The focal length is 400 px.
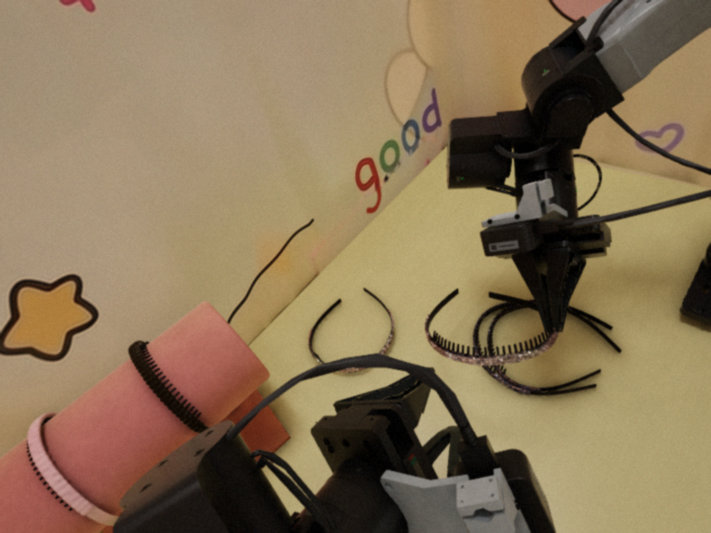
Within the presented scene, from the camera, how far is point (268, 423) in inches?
21.02

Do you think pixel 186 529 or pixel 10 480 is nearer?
pixel 186 529

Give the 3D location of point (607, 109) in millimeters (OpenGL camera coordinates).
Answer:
(219, 136, -345)

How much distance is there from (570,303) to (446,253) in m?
0.201

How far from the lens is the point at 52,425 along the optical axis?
379 mm

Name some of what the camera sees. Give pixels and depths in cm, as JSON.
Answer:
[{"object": "black headband", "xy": [145, 371], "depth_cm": 38.6}, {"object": "beaded headband", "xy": [450, 353], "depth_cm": 39.0}, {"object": "light pink headband", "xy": [36, 447], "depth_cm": 35.3}]

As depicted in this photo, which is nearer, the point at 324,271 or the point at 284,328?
the point at 284,328

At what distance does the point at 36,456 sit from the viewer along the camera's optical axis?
0.348m

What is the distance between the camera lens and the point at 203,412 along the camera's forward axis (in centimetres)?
40.5

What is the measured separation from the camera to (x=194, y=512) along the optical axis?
0.503 ft

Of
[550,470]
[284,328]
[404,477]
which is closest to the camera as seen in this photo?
[404,477]

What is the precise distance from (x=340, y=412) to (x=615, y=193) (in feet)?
2.087

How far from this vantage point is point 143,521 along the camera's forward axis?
151mm

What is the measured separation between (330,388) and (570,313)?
34.4 cm

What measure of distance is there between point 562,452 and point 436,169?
564 mm

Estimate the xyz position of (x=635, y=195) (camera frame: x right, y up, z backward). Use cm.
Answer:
(46.1, 11.6, -65.3)

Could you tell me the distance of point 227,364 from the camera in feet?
1.348

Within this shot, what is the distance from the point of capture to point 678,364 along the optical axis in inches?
18.46
